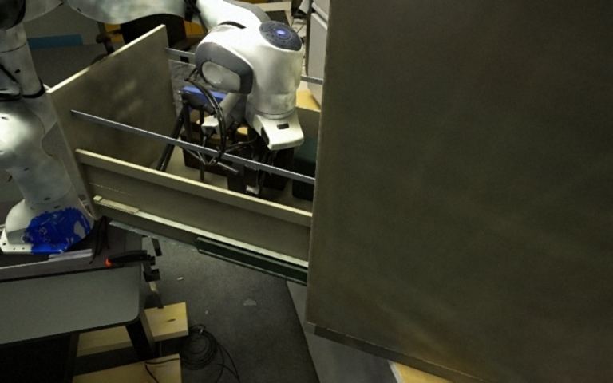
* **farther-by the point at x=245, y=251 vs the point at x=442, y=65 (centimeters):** 35.2
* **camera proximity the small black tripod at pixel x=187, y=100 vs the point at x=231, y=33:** point at x=231, y=33
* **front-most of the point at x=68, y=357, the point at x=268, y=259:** point at x=268, y=259
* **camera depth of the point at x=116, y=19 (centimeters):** 73.2
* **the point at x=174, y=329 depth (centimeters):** 175.0
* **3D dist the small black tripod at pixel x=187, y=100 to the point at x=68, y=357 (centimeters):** 119.9
